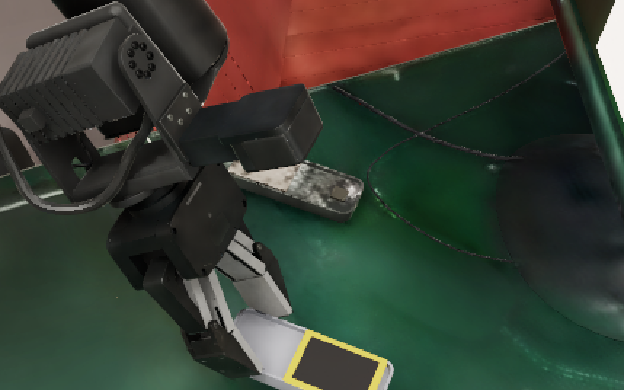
Depth reading at point <515, 243>?
Answer: approx. 1022 mm
depth from camera for the yellow framed handset at <313, 373>
Answer: approx. 832 mm
From where this photo was taken, how far away is point <131, 239>?
Answer: approx. 767 mm
Tell me the distance from the viewpoint to point <124, 127>.
Answer: approx. 810 mm
Guess how far point <554, 258> is from the lens.
Answer: approx. 1010 mm
what depth is point <13, 77> at
Answer: approx. 751 mm
Tell me if point <42, 101> is beyond 1100 mm from the camera. True or false?
Answer: false
Quick one: depth of point <521, 13>?
Answer: approx. 1314 mm
